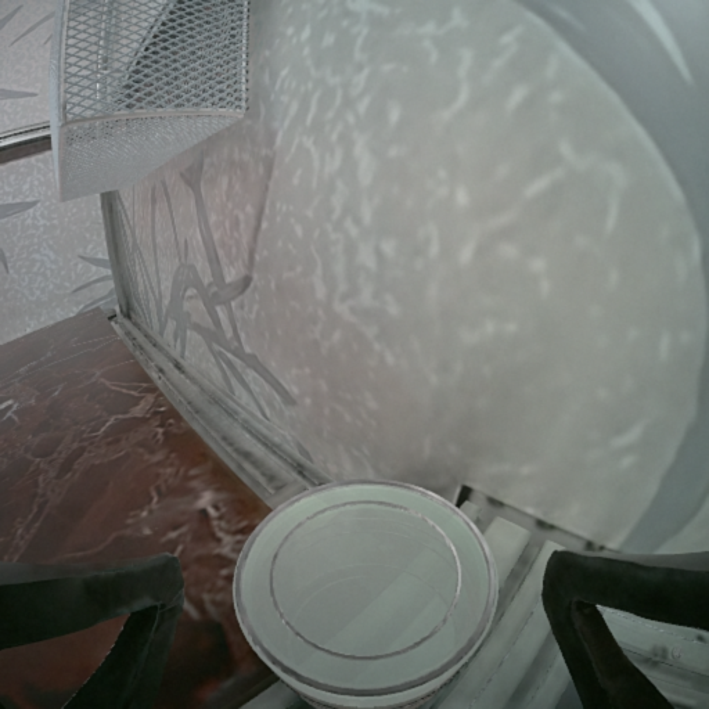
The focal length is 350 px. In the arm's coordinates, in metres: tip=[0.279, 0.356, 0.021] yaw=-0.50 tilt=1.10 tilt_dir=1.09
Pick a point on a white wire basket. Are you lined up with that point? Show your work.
White wire basket: at (159, 147)
Going straight down, the gripper lands at: (367, 608)
Gap right in the picture: about -0.132 m
Gap up in the picture: about 0.196 m
Picture right, in the arm's axes = (cos(yaw), sin(yaw)) = (cos(-0.50), sin(-0.50)) = (0.878, -0.479)
Picture up, in the arm's axes = (-sin(yaw), cos(yaw)) = (0.479, 0.878)
Move = gap right * picture right + gap up * picture up = -0.132 * (0.878, -0.479) + 0.196 * (0.479, 0.878) = (-0.022, 0.235) m
Target = tip + move = (0.279, 0.356) + (-0.022, 0.235) = (0.257, 0.591) m
Distance to move = sqrt((-0.022)^2 + 0.235^2) = 0.236 m
Lined up (within 0.02 m)? 0.236 >= 0.02, so no
